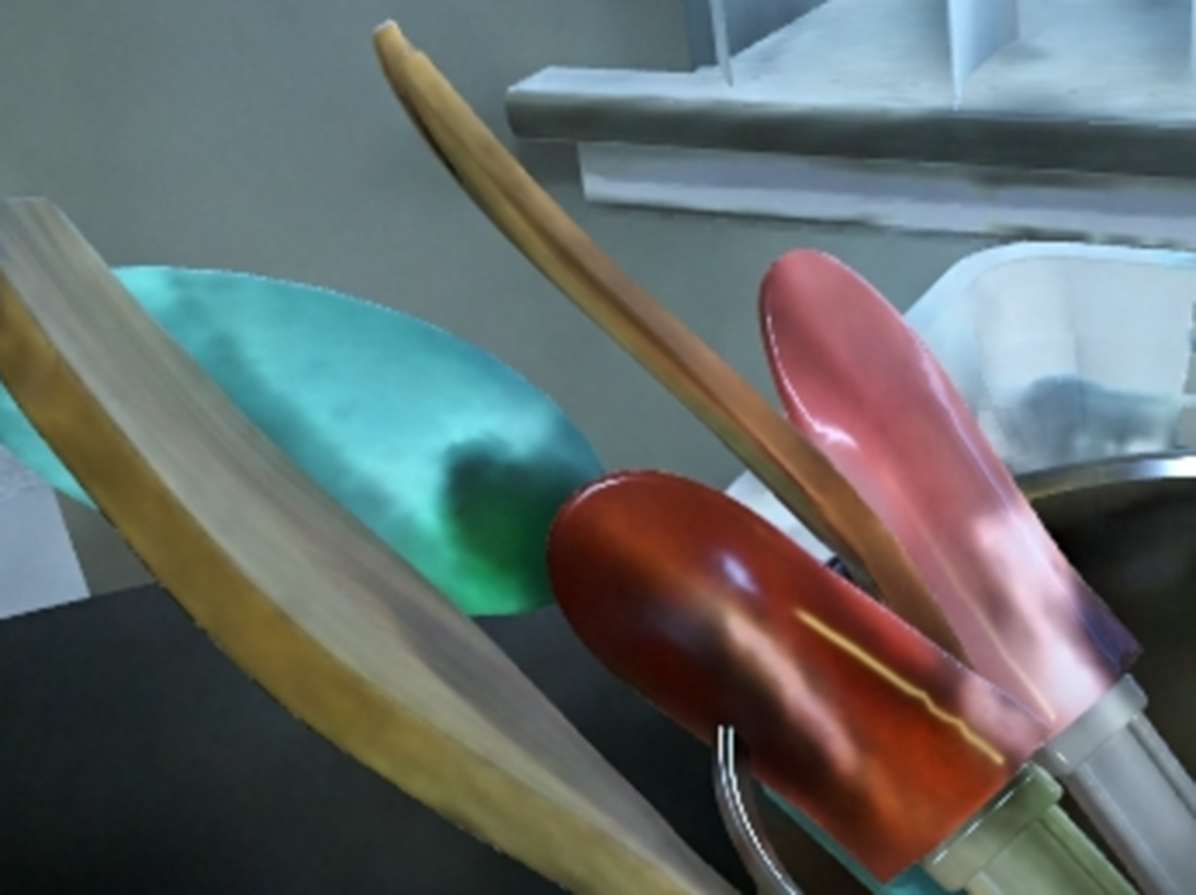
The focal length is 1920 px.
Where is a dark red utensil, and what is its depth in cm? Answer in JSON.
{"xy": [661, 568], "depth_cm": 24.8}
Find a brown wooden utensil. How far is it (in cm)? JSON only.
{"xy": [63, 312], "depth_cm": 17.3}
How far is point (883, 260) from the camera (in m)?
0.672
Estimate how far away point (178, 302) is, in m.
0.247
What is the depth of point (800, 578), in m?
0.251
